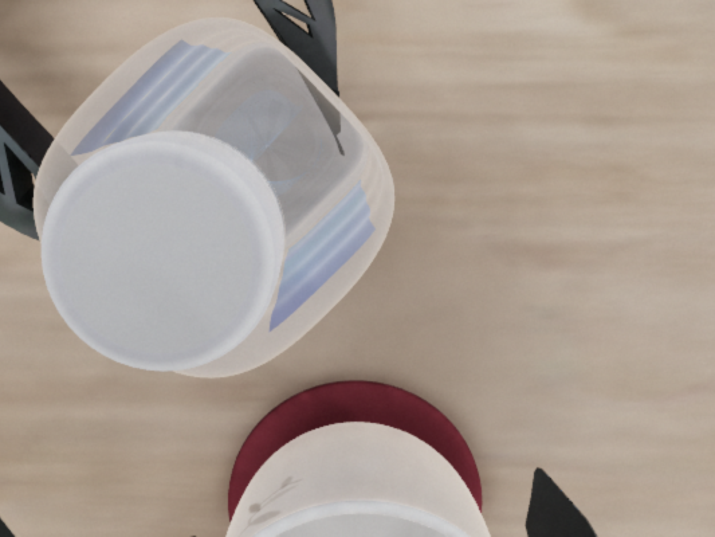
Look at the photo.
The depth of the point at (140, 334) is 14.0cm.
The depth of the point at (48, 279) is 13.9cm.
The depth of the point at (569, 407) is 37.6cm.
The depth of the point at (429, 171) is 35.9cm.
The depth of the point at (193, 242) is 13.7cm.
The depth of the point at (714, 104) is 35.6cm.
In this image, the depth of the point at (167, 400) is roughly 37.3cm.
